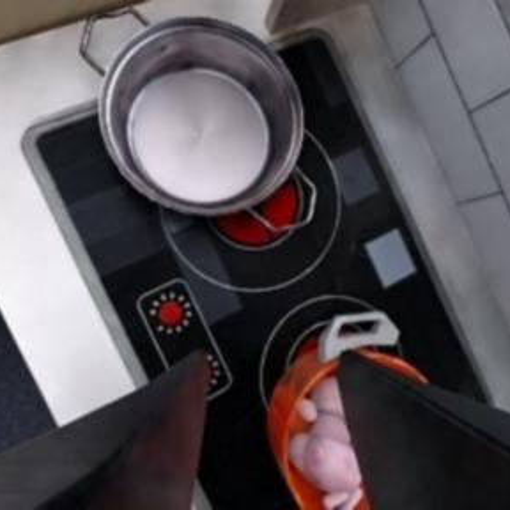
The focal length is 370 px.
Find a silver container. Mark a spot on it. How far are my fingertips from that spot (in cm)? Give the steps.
Where the fingertips would meet: pixel (273, 360), depth ≈ 10.6 cm
Silver container: pixel (200, 147), depth ≈ 20.4 cm
Ahead = object depth - fingertip depth = 20.4 - 10.6 = 9.8 cm
Right of the fingertips ≈ -3.3 cm
Down from the fingertips ≈ -8.9 cm
Distance = sqrt(ahead^2 + right^2 + down^2) = sqrt(9.8^2 + (-3.3)^2 + (-8.9)^2) = 13.6 cm
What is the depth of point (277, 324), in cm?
20.9
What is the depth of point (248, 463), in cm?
20.1
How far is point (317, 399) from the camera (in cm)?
19.1
